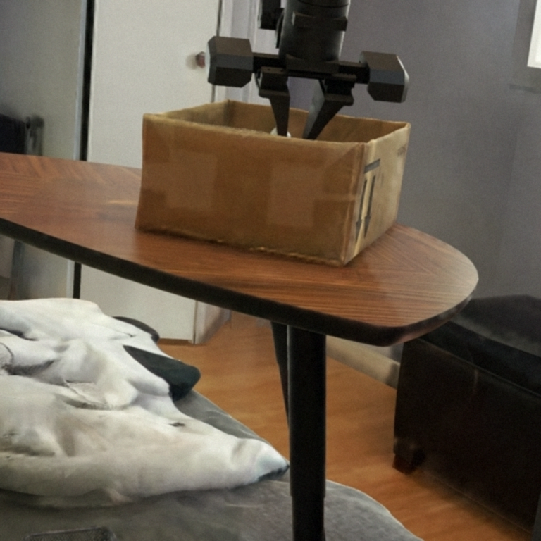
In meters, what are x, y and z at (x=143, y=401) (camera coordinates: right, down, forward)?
(-0.204, 0.211, 1.811)

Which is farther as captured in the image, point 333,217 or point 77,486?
point 77,486

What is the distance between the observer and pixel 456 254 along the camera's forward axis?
3.552ft

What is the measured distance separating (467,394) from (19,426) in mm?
1373

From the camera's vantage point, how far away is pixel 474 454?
265.0 centimetres

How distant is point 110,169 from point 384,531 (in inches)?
24.67

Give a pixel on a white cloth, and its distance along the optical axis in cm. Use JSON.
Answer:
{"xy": [108, 424], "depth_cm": 161.8}

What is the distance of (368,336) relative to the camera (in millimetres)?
828

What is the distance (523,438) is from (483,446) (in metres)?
0.125

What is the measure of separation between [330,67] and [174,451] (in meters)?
0.749

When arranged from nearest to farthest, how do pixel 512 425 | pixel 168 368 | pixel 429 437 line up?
pixel 168 368 < pixel 512 425 < pixel 429 437

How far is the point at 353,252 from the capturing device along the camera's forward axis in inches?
39.58

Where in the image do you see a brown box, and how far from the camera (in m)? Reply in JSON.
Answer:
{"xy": [258, 174], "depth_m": 0.977}

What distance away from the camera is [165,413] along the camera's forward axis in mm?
1820

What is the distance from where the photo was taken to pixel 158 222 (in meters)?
1.015

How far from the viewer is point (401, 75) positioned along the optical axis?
1.043 meters

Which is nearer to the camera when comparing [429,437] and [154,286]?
[154,286]

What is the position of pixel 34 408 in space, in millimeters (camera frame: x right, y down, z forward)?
(-337, 197, 1607)

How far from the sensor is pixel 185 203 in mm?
1001
